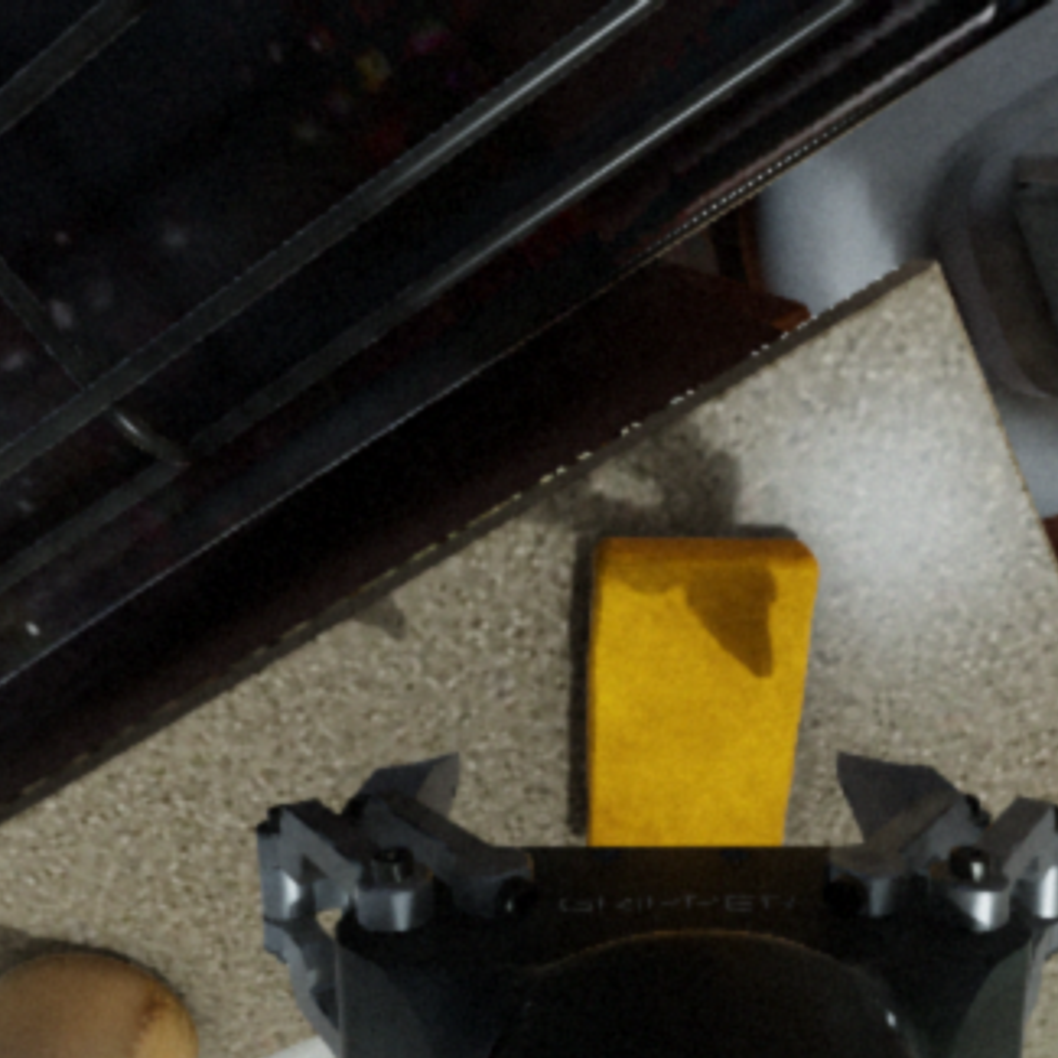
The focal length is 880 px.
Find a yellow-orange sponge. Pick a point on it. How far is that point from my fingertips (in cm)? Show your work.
Where the fingertips would meet: at (645, 748), depth ≈ 23.4 cm
Yellow-orange sponge: at (672, 737), depth ≈ 26.2 cm
Ahead = object depth − fingertip depth = 26.2 − 23.4 = 2.8 cm
Right of the fingertips ≈ 0.9 cm
Down from the fingertips ≈ 0.1 cm
Total distance = √(ahead² + right² + down²) = √(2.8² + 0.9² + 0.1²) = 2.9 cm
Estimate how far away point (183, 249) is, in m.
0.255
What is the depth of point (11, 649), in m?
0.289
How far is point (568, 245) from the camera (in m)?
0.239
